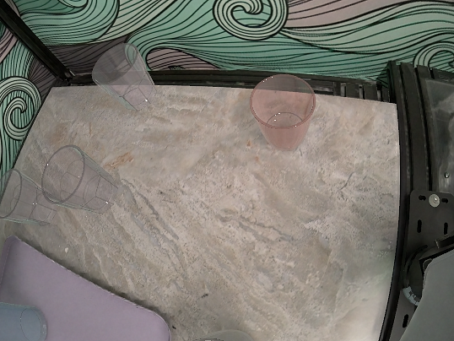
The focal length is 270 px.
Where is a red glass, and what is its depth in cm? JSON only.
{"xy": [278, 101], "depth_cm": 34.3}
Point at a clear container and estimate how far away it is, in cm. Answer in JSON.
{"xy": [86, 181], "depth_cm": 31.3}
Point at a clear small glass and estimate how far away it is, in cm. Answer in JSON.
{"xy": [109, 73], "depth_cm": 42.5}
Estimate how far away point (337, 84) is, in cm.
38.4
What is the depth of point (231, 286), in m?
0.292
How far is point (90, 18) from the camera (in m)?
0.443
